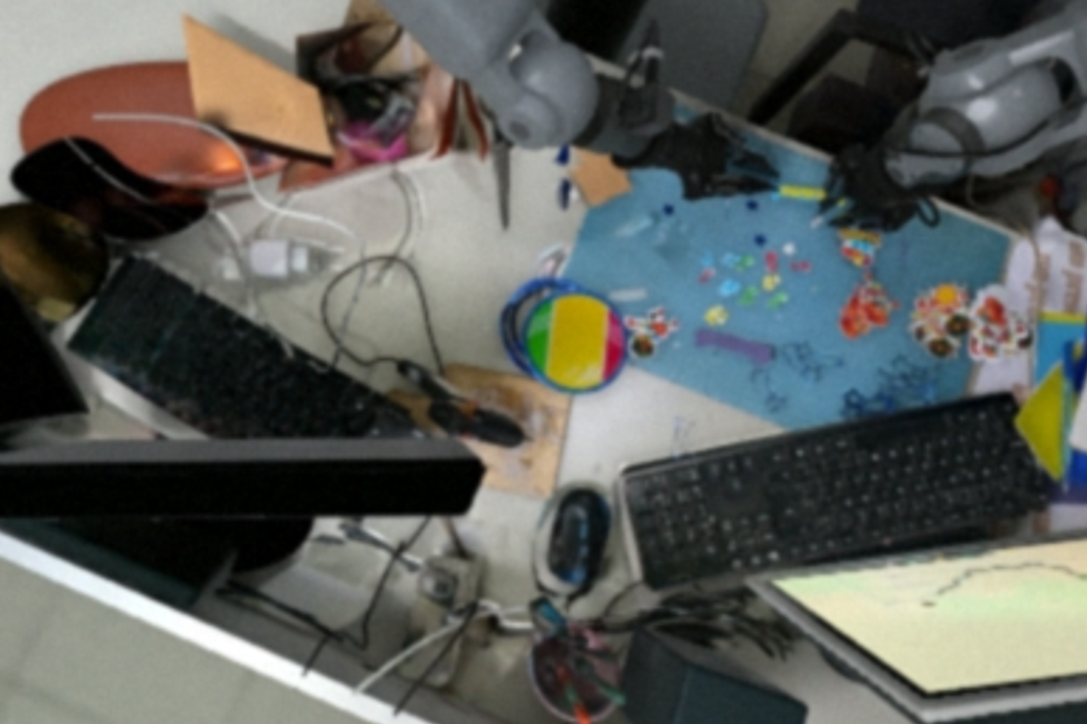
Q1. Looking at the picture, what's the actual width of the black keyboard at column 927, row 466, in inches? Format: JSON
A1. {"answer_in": 5.1}

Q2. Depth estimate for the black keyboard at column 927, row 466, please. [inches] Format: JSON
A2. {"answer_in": 38.9}

